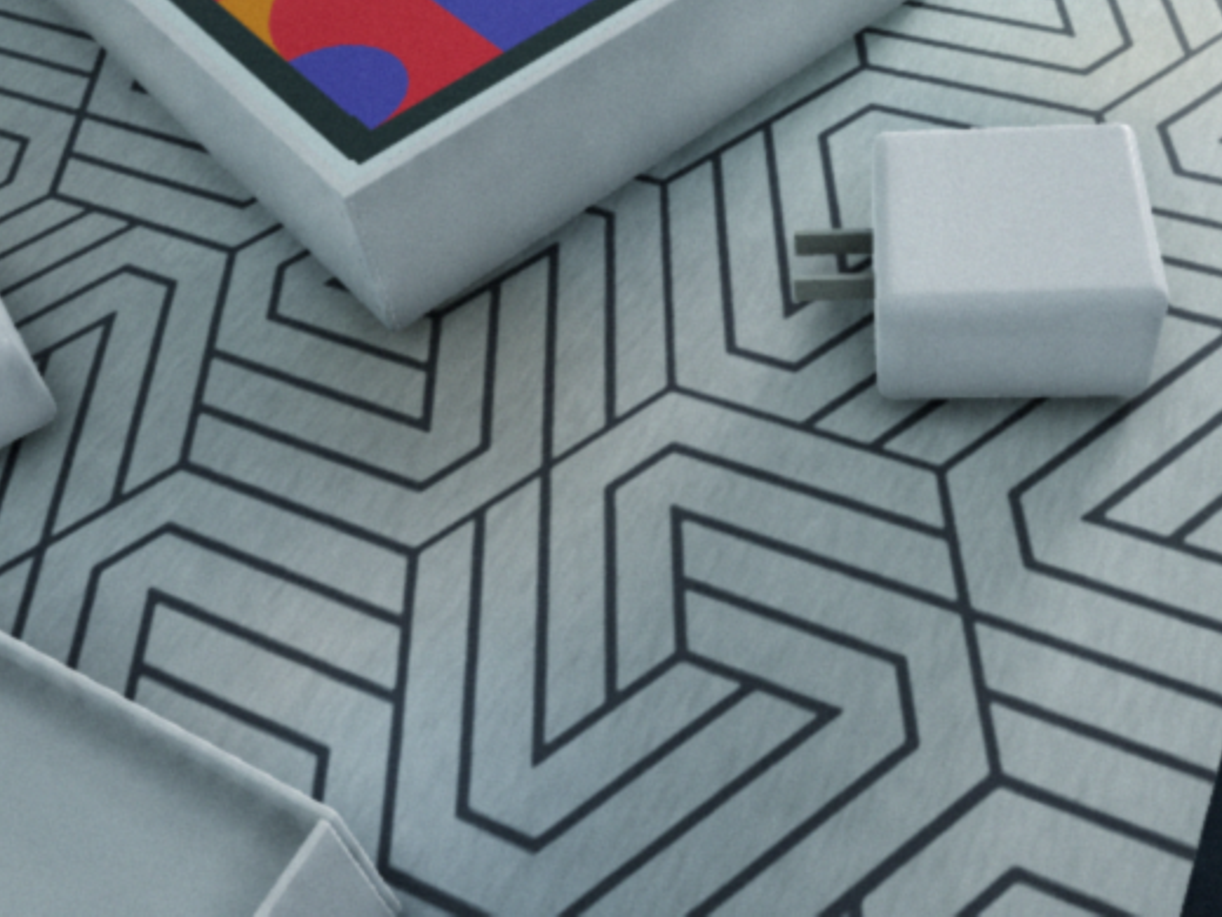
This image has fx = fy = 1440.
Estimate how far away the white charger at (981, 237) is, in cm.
29.0
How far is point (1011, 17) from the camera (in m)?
0.360
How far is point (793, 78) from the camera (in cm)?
35.4
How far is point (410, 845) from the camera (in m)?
0.238
